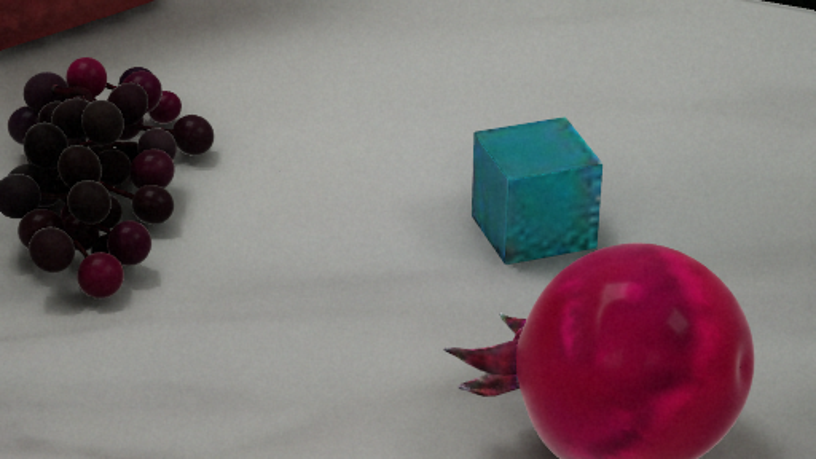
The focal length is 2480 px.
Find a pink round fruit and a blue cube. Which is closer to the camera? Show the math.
Pink round fruit: pixel (651, 317), depth ≈ 83.7 cm
Blue cube: pixel (528, 188), depth ≈ 98.3 cm
Comparison: 83.7 < 98.3
Closer to the camera: pink round fruit
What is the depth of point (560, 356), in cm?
84.4
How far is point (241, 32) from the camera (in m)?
1.171
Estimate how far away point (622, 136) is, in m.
1.090
